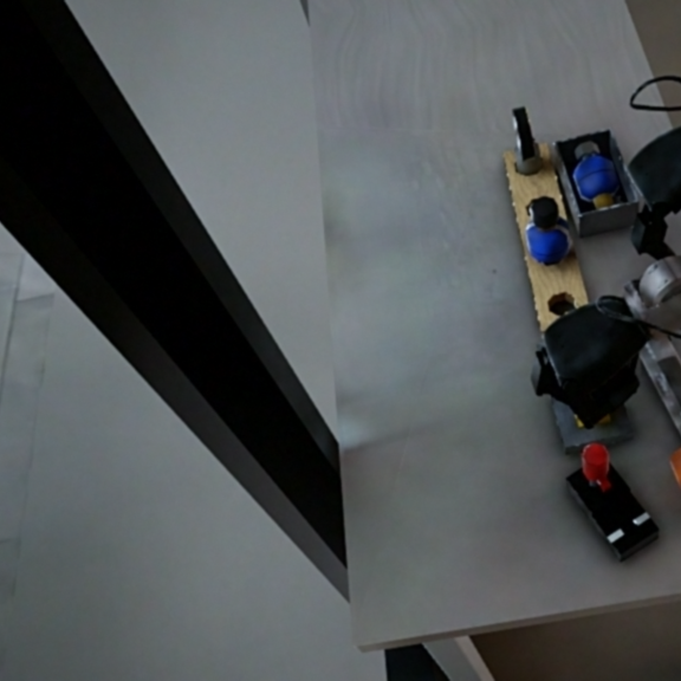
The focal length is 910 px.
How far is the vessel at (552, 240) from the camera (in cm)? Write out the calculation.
Real span ≈ 4.6 cm
Edges: (527, 244), (569, 239)
Apparent span = √((569 - 527)² + (244 - 239)²) = 42 px
Distance = focal length · real span / apparent span = 910 · 4.6 / 42 = 99.7 cm
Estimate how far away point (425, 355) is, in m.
1.016
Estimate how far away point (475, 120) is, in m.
1.196
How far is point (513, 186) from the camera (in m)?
1.096
